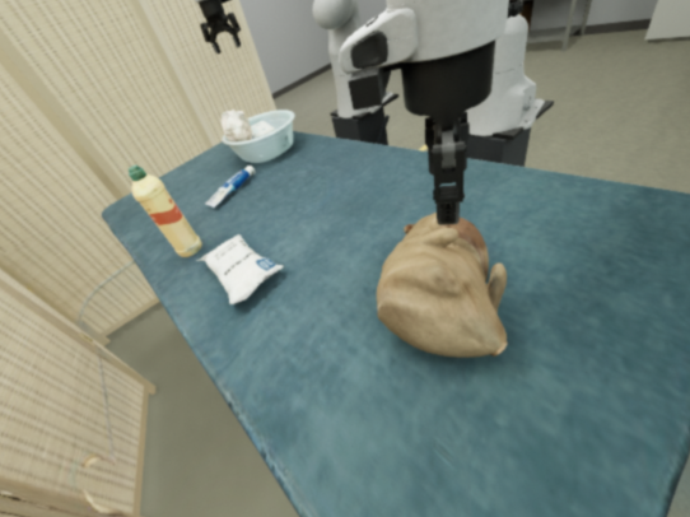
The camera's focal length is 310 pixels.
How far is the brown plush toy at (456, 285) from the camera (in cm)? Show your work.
Real size ≈ 15.9 cm
Edges: (378, 285), (505, 285)
Size in the image = 505 - 378 = 127 px
Depth = focal length × real size / size in the image = 310 × 15.9 / 127 = 38.8 cm
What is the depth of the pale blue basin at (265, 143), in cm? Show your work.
Real size ≈ 23.2 cm
Edges: (238, 155), (295, 115)
Size in the image = √((295 - 238)² + (155 - 115)²) = 70 px
Depth = focal length × real size / size in the image = 310 × 23.2 / 70 = 102.7 cm
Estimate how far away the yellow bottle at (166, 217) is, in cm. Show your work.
Real size ≈ 20.2 cm
Edges: (141, 179), (192, 255)
Size in the image = √((192 - 141)² + (255 - 179)²) = 92 px
Depth = focal length × real size / size in the image = 310 × 20.2 / 92 = 68.1 cm
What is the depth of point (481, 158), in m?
0.814
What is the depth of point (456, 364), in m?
0.391
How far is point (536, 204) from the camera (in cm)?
55.8
